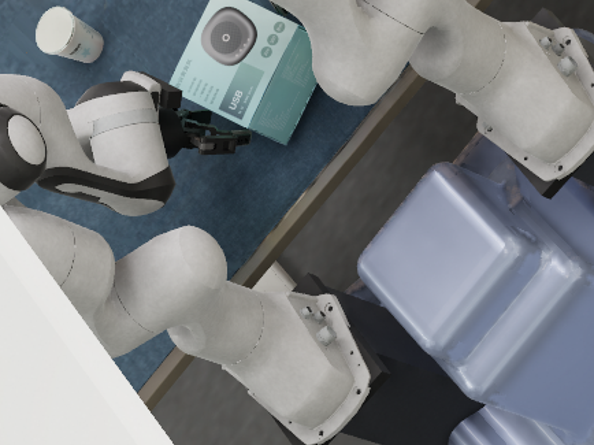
how far away is the point at <544, 177> from the camera in this shot
[feet]
13.2
Estimate how far from the lens the white paper cup at <81, 39> is. [feet]
15.0
Range to the point at <378, 63>, in feet?
12.5
Camera-to-point at <345, 74> range, in feet?
12.5
Need depth of the point at <346, 17> from the camera. [feet]
12.3
